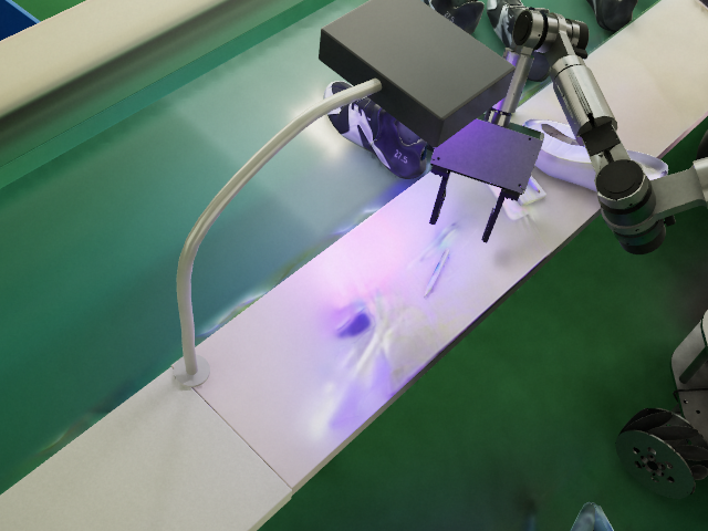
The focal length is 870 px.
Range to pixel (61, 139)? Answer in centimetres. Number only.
140
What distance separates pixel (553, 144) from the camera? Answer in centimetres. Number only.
146
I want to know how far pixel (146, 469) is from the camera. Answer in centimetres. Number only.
109
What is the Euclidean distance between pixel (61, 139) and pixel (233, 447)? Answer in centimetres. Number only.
61
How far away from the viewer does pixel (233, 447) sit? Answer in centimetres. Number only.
112
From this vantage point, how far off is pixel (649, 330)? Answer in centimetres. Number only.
210
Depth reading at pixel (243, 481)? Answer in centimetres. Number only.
110
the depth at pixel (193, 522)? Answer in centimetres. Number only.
106
